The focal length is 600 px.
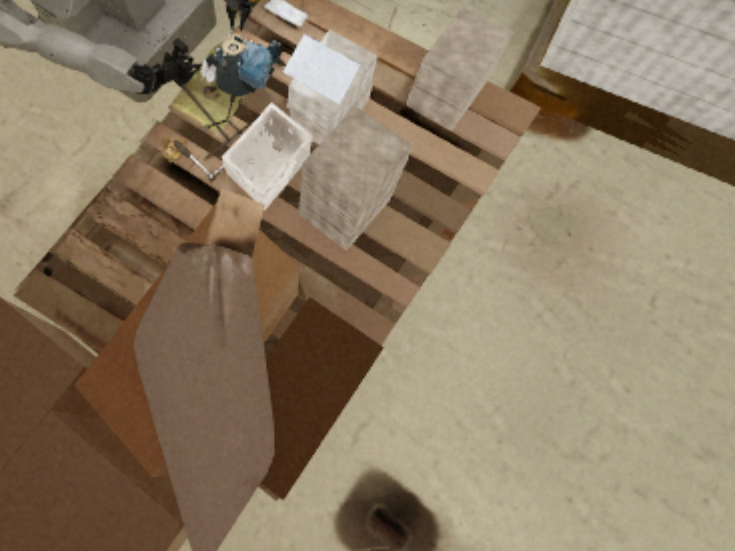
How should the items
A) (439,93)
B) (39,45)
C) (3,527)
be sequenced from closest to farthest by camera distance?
(3,527) → (39,45) → (439,93)

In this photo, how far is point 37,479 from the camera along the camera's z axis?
1.328m

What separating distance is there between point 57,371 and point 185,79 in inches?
36.85

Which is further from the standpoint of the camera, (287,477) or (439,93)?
(439,93)

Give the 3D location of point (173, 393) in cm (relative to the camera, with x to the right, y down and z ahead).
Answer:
(-45.1, 28.0, 135.8)

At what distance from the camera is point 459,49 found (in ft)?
5.922

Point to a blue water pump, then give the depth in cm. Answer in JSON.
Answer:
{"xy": [239, 69], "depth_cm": 177.8}

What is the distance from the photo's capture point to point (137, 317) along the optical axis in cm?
144.1

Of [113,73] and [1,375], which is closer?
[1,375]

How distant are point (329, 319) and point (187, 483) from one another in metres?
0.510

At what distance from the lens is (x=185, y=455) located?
1.325m

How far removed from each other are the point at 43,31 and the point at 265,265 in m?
0.944

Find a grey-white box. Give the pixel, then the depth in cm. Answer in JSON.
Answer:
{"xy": [307, 105], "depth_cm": 174.1}

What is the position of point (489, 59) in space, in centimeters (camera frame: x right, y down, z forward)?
(35.1, -63.2, 180.7)

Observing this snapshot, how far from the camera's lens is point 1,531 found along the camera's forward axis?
4.222 feet

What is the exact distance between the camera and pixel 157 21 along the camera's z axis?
2.044m

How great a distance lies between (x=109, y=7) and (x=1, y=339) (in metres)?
1.283

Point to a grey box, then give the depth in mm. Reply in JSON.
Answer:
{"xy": [461, 75], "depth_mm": 1780}

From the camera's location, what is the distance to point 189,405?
53.28 inches

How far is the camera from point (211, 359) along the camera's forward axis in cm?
138.9
